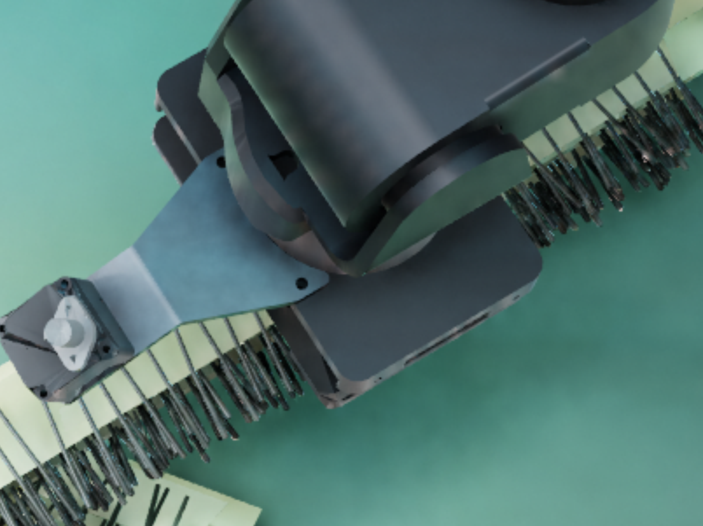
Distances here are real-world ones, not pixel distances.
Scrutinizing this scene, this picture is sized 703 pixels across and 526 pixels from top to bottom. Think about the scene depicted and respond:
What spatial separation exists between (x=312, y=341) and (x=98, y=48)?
19.5 centimetres

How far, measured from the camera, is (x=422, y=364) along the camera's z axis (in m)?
1.23

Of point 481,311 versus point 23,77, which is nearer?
point 481,311

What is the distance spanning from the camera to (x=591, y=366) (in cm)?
123.2

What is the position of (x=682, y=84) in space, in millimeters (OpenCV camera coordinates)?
(99, -53, 1207)

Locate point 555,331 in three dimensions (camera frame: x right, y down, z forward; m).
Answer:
(0.062, 0.021, 1.235)

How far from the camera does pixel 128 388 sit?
1.16m

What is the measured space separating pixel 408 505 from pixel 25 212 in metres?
0.15

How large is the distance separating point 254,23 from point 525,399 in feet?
0.86

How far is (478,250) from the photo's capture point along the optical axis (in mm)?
1091

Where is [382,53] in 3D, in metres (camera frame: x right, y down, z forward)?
(0.008, -0.051, 0.989)

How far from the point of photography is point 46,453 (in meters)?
1.15

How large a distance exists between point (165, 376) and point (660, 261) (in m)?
0.17

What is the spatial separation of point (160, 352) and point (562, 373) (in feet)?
0.45

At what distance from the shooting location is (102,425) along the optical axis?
3.784 feet

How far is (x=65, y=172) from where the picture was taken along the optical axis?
4.084ft

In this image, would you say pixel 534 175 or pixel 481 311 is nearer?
pixel 481 311

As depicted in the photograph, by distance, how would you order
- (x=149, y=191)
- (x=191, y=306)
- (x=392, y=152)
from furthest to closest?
1. (x=149, y=191)
2. (x=191, y=306)
3. (x=392, y=152)

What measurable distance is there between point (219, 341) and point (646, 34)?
0.671 ft

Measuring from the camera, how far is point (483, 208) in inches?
43.10

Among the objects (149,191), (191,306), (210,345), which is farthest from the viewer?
(149,191)

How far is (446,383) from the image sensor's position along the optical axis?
1.23 meters

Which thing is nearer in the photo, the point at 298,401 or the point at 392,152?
the point at 392,152
